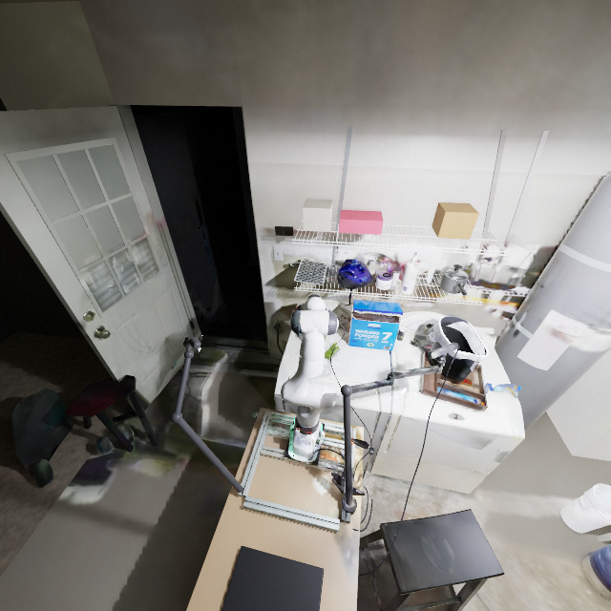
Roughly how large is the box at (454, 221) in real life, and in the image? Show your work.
Physical size ≈ 21.1 cm
Endpoints: (454, 238), (456, 203)
Size in the image = √((456 - 454)² + (238 - 203)²) = 35 px
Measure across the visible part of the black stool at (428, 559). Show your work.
Physical size ≈ 46.3 cm
Endpoints: (388, 559), (497, 559)
Size in the image = 497 - 388 = 109 px
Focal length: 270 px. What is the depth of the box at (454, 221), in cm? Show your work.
Distance from the camera = focal length · physical size / size in the image = 270 · 21.1 / 35 = 162.8 cm
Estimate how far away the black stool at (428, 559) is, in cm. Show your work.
Distance from the camera = focal length · physical size / size in the image = 270 · 46.3 / 109 = 114.7 cm
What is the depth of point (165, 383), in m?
2.475
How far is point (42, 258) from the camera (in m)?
1.393
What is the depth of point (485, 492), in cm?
195.7
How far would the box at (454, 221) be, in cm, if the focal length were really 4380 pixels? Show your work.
Distance from the camera = focal length · physical size / size in the image = 4380 · 21.1 / 35 = 2640.5 cm
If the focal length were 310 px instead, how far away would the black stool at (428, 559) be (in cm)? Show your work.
Distance from the camera = focal length · physical size / size in the image = 310 · 46.3 / 109 = 131.7 cm
